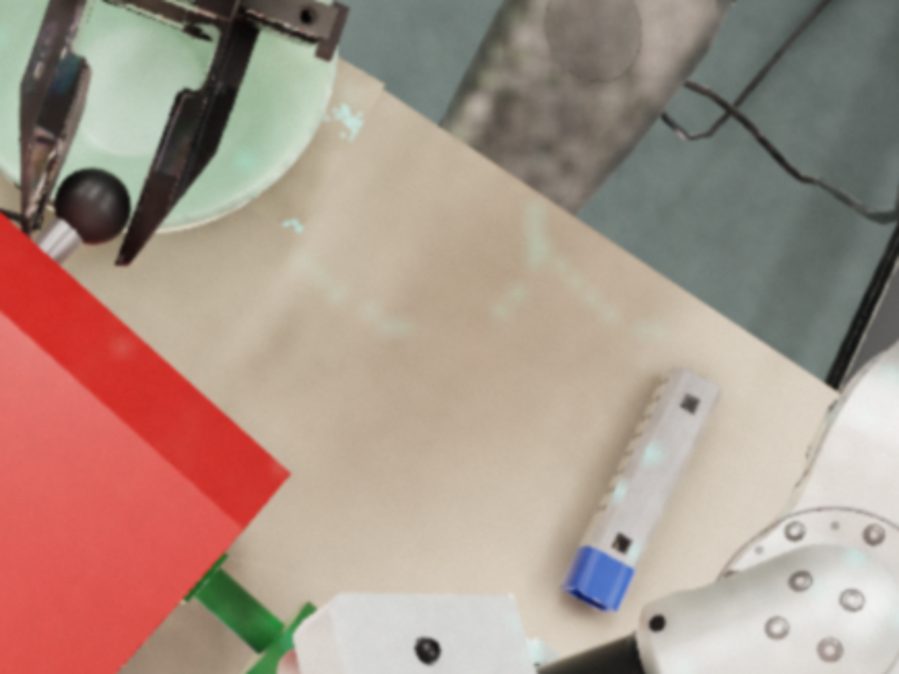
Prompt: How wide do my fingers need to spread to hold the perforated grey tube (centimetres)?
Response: 2.2 cm.

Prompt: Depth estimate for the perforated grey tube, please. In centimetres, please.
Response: 54.3 cm.

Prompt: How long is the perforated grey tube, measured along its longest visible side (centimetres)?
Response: 9.2 cm.

